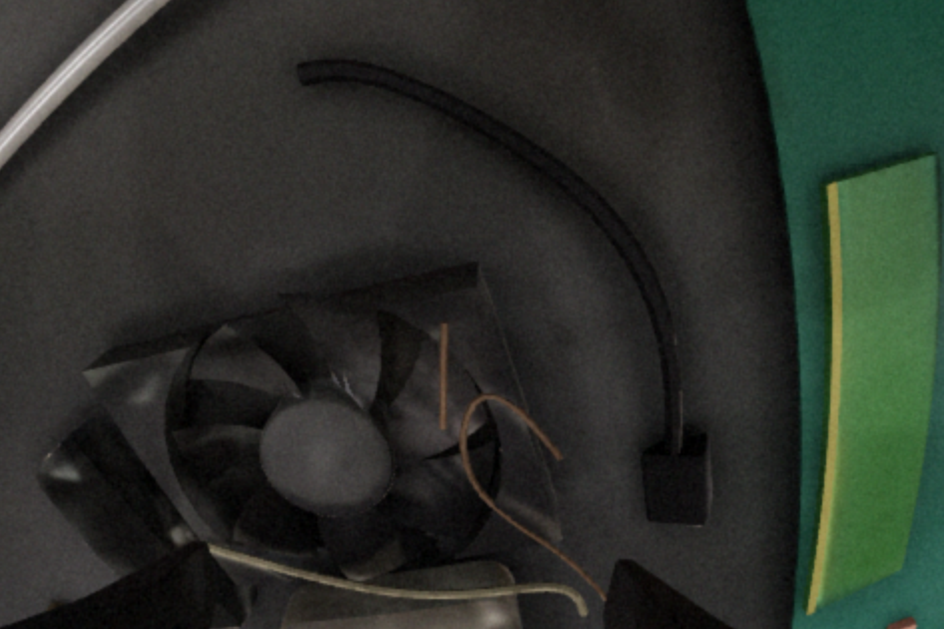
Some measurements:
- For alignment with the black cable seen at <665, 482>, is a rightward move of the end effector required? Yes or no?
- Yes.
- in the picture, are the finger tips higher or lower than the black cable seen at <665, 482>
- Lower.
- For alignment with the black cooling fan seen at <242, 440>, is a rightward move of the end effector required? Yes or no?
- No.
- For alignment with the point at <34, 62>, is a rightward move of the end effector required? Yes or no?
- No.
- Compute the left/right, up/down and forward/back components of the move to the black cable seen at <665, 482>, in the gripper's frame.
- Right by 0.066 m, down by 0.014 m, forward by 0.053 m.
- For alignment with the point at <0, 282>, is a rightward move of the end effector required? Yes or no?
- No.
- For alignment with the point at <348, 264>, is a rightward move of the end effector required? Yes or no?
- No.
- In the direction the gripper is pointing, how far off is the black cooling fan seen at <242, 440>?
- 0.051 m.
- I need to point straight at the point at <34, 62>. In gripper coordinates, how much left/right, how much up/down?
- Left by 0.100 m, up by 0.098 m.
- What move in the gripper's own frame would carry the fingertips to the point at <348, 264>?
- Left by 0.017 m, up by 0.042 m, forward by 0.062 m.
